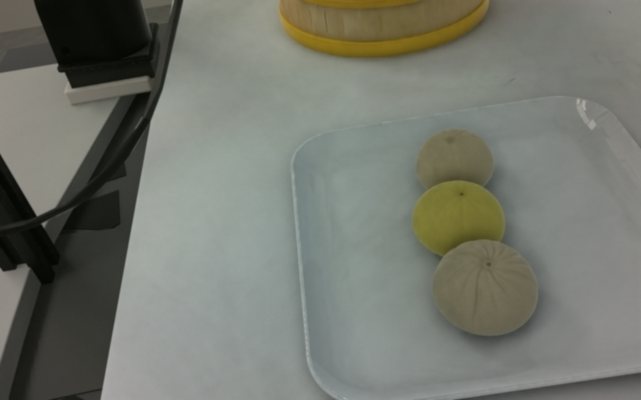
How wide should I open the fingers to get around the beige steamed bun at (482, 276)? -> Maybe 5.3 cm.
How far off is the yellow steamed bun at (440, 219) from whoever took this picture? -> It's about 35.5 cm away.
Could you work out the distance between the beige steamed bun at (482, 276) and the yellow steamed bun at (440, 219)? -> Straight line: 5.1 cm.
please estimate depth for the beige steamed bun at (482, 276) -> Roughly 31.4 cm.
